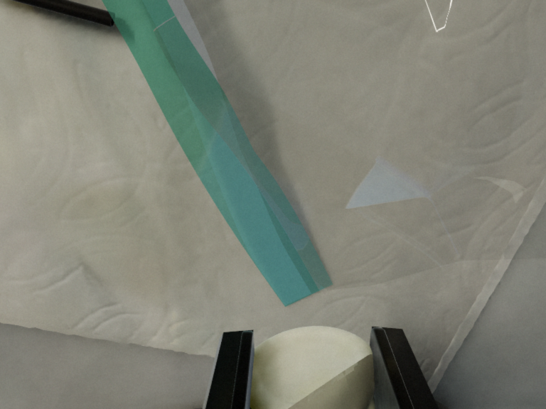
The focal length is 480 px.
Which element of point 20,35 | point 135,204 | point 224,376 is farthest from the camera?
point 135,204

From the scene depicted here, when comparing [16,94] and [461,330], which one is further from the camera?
[461,330]

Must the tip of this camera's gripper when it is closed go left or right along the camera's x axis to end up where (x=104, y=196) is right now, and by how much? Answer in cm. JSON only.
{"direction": "left", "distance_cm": 5.9}

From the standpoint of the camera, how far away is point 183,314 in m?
0.170

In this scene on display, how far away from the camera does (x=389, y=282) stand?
173 mm

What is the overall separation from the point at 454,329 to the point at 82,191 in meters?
0.142

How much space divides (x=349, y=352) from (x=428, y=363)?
113 mm

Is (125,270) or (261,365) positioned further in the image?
(125,270)

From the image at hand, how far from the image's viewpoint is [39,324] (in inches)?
6.50

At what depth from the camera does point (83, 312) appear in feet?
0.542

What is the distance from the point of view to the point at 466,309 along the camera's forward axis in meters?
0.180

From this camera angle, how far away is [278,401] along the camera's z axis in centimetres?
8.1

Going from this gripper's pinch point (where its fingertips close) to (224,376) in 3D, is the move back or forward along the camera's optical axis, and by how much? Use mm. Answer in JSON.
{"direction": "back", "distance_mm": 18}

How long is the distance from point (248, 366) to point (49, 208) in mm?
96

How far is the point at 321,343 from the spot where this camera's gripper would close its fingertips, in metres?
0.006

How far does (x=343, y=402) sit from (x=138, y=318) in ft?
0.339

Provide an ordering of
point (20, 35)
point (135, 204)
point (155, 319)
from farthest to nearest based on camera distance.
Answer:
point (155, 319)
point (135, 204)
point (20, 35)

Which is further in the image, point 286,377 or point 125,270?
point 125,270

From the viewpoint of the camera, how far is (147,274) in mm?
162

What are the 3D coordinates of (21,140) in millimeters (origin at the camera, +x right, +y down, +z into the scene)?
(-70, -18, 136)

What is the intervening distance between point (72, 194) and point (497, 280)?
0.149 meters

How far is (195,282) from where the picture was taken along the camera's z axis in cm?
16.4

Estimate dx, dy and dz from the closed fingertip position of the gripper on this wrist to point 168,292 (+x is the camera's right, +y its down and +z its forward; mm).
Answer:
(-43, -3, 70)

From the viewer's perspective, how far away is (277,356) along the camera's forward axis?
9.4 centimetres

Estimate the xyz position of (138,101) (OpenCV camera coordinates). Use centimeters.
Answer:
(-3.7, -2.9, 13.5)

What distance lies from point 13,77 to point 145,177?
4.3cm

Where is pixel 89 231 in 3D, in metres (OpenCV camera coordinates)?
(-0.057, 0.009, 0.152)
